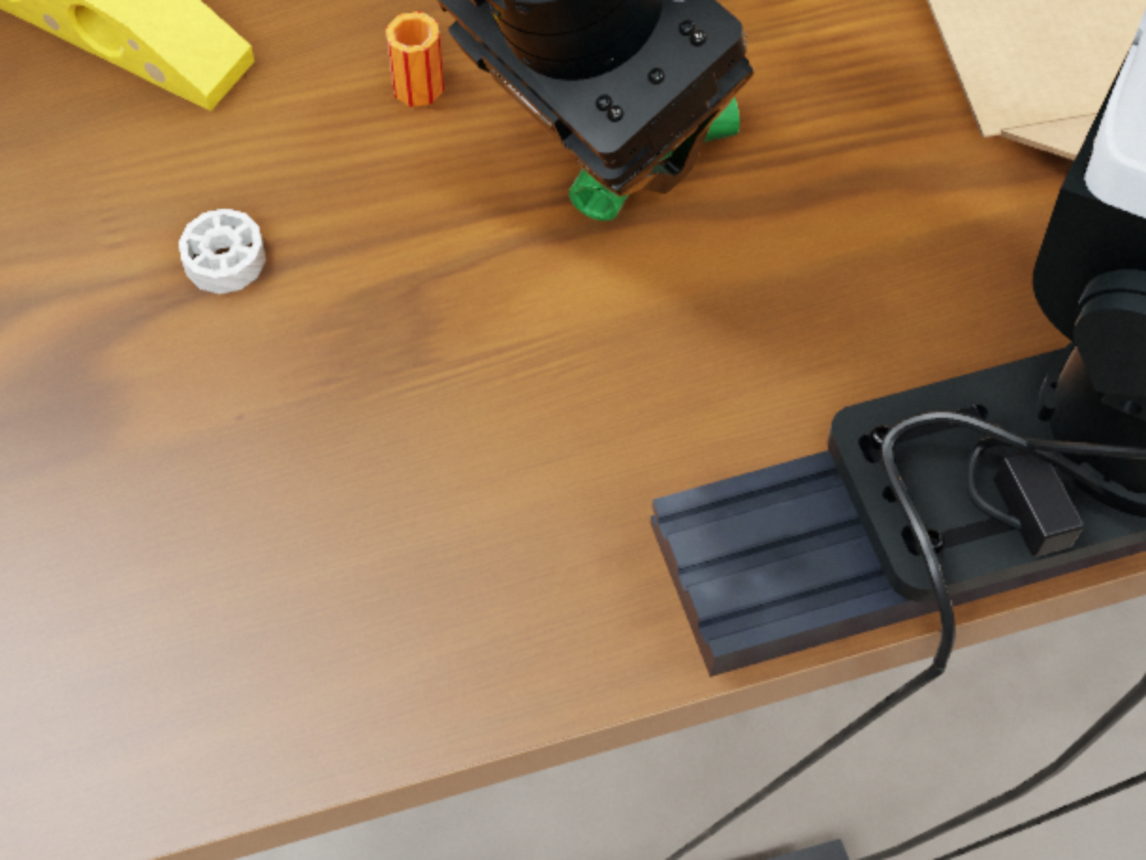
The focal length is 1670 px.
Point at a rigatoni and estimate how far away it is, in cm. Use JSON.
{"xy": [424, 79], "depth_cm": 68.5}
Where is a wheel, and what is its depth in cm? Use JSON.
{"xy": [206, 228], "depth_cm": 66.6}
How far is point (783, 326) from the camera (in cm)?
62.9
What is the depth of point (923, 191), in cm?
65.6
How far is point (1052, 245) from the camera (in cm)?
46.4
